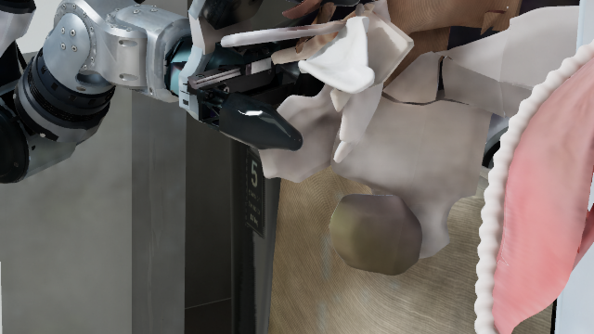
distance the crumpled cloth at 423,149 to the surface at 339,235: 0.08 meters.
the surface at 513,296-to-crumpled cloth at 423,149 depth gap: 0.40 meters.
viewer distance to the surface at 339,235: 1.40 meters.
spatial distance the surface at 419,240 to the surface at 254,165: 0.46 meters.
the surface at 466,100 camera depth: 1.36 meters.
line length the surface at 480,15 to the surface at 466,100: 0.06 meters.
